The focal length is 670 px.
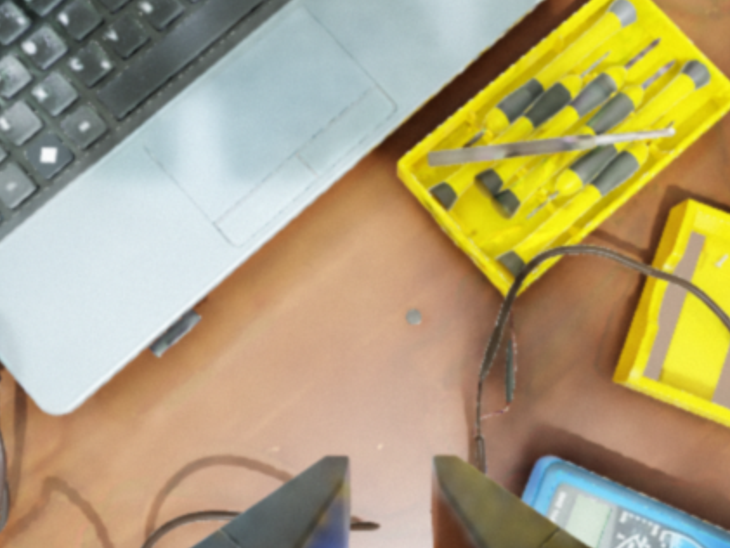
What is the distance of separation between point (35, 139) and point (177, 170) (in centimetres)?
6.2

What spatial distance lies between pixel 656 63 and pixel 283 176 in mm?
181

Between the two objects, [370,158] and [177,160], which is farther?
[370,158]

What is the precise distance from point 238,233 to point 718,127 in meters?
0.223

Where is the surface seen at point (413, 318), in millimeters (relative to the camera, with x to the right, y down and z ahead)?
(22, 20, 293)

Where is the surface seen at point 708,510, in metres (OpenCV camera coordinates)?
(0.147, 0.102, 0.278)

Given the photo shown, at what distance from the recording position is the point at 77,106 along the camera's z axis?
0.289 meters

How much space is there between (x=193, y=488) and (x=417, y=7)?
0.751 ft

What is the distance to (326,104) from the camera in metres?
0.286

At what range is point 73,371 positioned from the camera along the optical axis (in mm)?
274

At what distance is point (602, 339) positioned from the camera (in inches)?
11.45

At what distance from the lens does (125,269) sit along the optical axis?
0.278m

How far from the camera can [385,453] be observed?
28.7 cm

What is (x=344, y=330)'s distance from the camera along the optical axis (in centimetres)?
29.5

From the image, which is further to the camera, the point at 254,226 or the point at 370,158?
the point at 370,158

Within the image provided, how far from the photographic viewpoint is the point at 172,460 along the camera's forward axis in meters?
0.290
